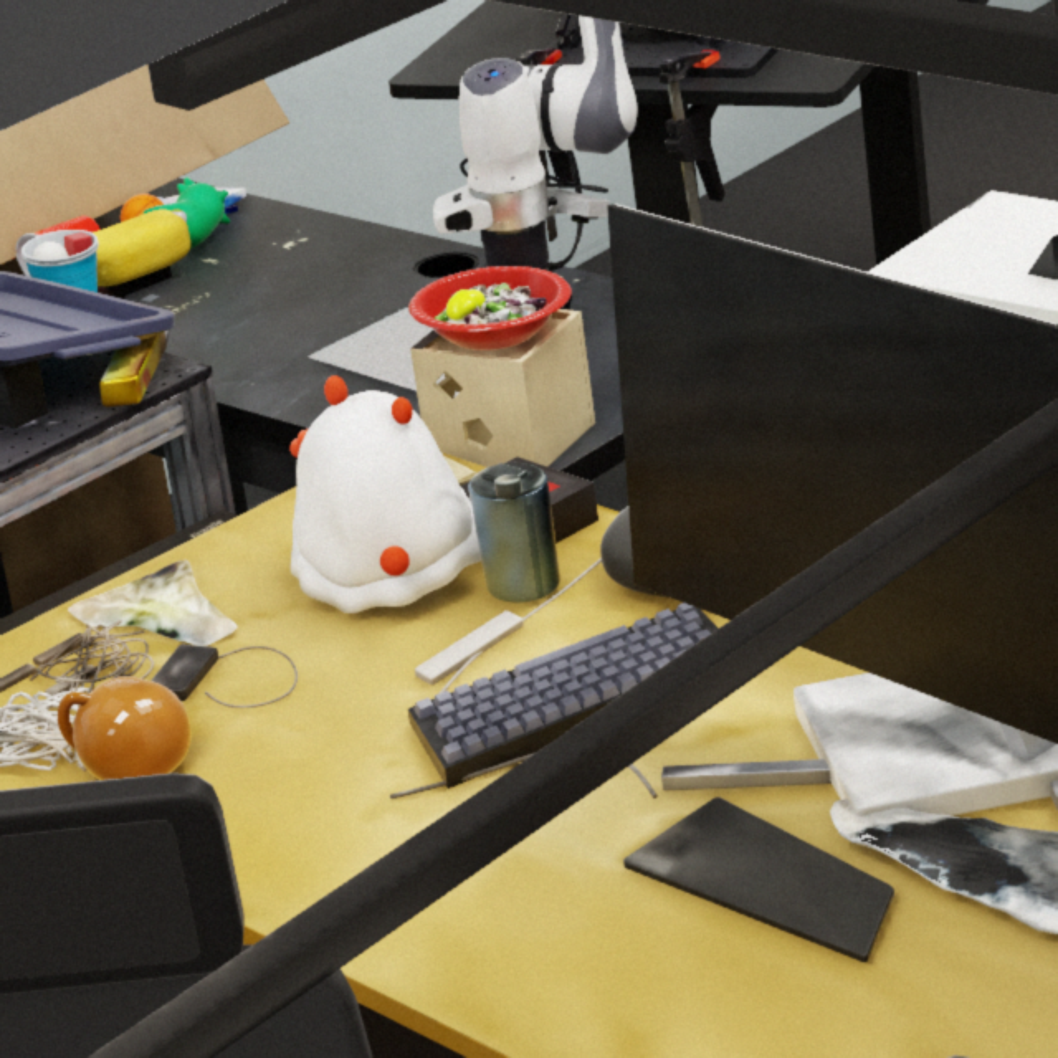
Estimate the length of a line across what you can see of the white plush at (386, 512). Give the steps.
Actual span ~ 21.4 cm
Edge pixels: (386, 392), (386, 606)
Apparent span = 606 - 392 = 214 px
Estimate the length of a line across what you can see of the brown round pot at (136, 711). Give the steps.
Actual span ~ 12.0 cm
Edge pixels: (61, 733), (188, 720)
Apparent span = sqrt((188 - 61)**2 + (733 - 720)**2) = 128 px
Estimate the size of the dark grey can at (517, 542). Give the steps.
Actual span ~ 14.0 cm
Edge pixels: (504, 462), (527, 601)
Apparent span = sqrt((527 - 504)**2 + (601 - 462)**2) = 141 px
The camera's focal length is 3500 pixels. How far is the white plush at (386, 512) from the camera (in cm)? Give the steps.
Distance from the camera = focal length * actual span / apparent span = 3500 * 21.4 / 214 = 350.0 cm
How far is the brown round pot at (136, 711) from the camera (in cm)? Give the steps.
Distance from the camera = focal length * actual span / apparent span = 3500 * 12.0 / 128 = 328.1 cm
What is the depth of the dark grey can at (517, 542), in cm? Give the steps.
Distance from the camera = focal length * actual span / apparent span = 3500 * 14.0 / 141 = 347.5 cm
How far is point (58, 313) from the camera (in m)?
4.058
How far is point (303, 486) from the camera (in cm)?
354.0
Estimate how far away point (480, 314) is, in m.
3.808
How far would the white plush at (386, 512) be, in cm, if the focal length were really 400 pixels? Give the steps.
Distance from the camera = focal length * actual span / apparent span = 400 * 21.4 / 214 = 40.0 cm
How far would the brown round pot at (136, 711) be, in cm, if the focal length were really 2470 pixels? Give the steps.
Distance from the camera = focal length * actual span / apparent span = 2470 * 12.0 / 128 = 231.6 cm
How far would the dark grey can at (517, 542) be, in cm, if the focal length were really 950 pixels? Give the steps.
Distance from the camera = focal length * actual span / apparent span = 950 * 14.0 / 141 = 94.3 cm
